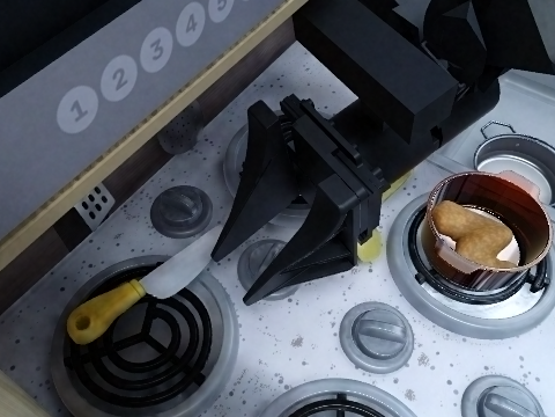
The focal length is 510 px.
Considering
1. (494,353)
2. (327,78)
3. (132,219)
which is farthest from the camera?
(327,78)

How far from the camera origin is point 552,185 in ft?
1.78

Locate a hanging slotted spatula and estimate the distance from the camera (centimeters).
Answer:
(109,203), 39.4 centimeters

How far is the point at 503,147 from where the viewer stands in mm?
559

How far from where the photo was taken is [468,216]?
39.2 cm

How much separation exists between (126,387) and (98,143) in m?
0.23

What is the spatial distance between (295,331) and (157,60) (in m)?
0.26

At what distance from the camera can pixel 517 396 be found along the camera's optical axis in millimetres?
342

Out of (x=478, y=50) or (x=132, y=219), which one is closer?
(x=478, y=50)

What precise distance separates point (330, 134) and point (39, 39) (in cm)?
17.6

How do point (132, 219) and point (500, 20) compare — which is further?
point (132, 219)

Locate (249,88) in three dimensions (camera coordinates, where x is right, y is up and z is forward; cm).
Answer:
(-3.0, 12.5, 52.9)

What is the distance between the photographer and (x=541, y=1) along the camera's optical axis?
21.9cm

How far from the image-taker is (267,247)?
40.5 cm

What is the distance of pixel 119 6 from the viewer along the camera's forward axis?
5.45 inches

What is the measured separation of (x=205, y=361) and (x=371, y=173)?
0.575ft

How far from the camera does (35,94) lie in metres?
0.13

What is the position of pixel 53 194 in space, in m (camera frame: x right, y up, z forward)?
(-0.066, 0.004, 0.148)

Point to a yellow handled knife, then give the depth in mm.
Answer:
(80, 324), 349 mm

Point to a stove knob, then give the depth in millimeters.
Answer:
(383,327), 358 millimeters
